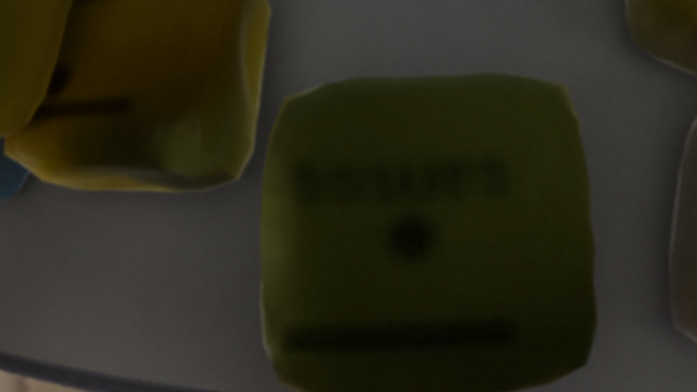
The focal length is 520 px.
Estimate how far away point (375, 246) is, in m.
0.149
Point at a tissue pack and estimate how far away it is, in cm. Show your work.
Pixel: (423, 262)
Edge pixels: (260, 243), (591, 231)
Size in pixels = √((591 − 260)² + (243 − 231)²) = 331 px
Actual size ≈ 10.0 cm
Distance = focal length × actual size ÷ size in pixels = 520 × 10.0 ÷ 331 = 15.7 cm
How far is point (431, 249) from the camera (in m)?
0.149
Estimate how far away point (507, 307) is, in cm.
14.4
